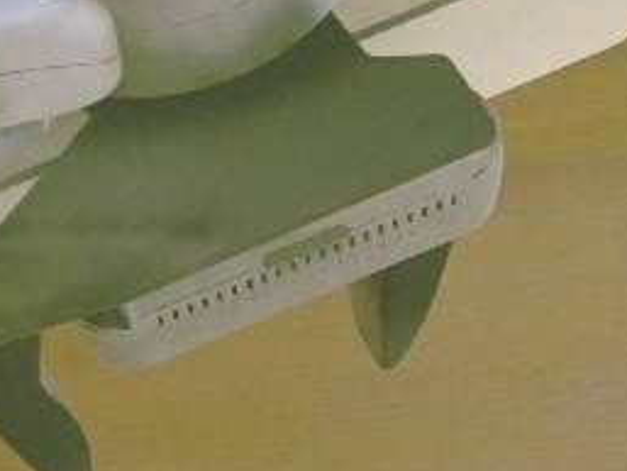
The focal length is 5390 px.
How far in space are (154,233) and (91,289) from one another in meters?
0.017

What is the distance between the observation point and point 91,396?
4.597 feet

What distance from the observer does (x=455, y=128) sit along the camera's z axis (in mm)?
1002

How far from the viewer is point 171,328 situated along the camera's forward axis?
99.9cm

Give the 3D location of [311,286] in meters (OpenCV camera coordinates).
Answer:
(0.000, 0.010, 1.009)

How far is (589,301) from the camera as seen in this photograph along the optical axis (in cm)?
142.2

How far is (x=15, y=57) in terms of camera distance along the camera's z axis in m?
0.977

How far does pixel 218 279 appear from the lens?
0.993m

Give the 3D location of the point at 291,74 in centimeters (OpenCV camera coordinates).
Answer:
(-0.4, -3.0, 101.1)

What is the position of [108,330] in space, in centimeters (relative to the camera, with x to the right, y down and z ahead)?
(-3.8, 1.8, 99.5)

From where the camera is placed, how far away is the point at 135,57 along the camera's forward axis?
98.4 centimetres

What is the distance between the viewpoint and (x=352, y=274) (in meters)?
1.013

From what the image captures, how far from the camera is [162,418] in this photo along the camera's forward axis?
1403 mm
